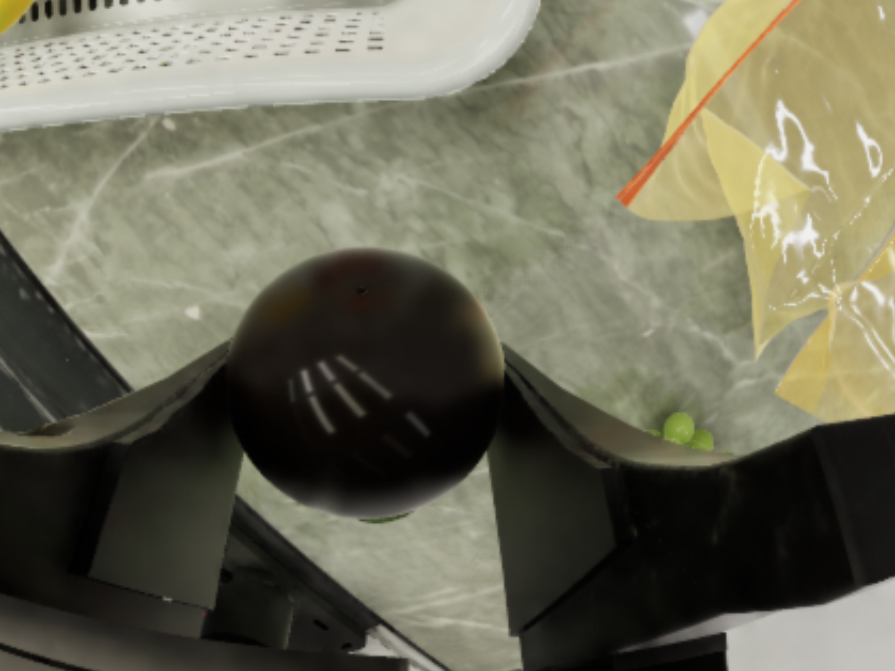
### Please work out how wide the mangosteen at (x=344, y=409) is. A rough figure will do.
about 6 cm

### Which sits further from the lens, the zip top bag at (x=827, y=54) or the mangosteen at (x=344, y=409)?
the zip top bag

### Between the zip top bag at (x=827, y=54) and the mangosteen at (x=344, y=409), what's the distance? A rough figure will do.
about 34 cm

